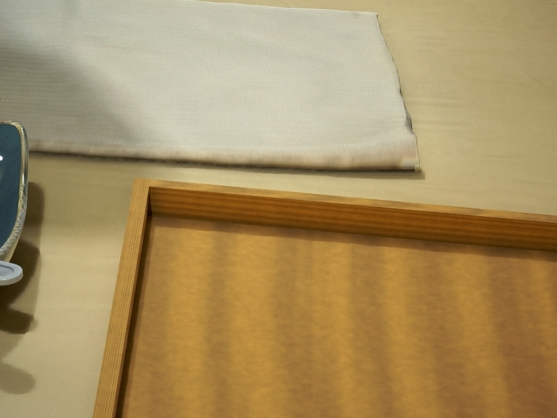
distance from camera to the wooden tray located at [268, 209]	104 centimetres
the point at [148, 120] range from camera	114 centimetres
depth reading for the point at [371, 110]	117 centimetres
direct distance the wooden tray located at [268, 209]–the point at [148, 120]	13 centimetres
